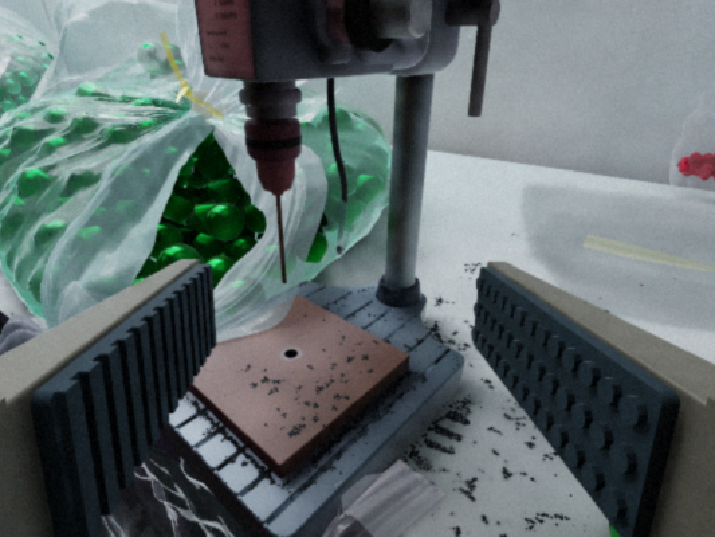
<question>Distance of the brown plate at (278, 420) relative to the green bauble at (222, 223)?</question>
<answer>23.6 cm</answer>
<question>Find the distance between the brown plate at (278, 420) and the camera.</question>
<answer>22.7 cm</answer>
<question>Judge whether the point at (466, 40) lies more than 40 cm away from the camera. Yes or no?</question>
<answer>Yes</answer>
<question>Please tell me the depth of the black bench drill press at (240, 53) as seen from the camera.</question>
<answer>16.9 cm</answer>
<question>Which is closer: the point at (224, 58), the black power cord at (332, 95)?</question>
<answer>The point at (224, 58)</answer>
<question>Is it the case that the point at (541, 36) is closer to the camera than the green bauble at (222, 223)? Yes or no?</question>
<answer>No</answer>
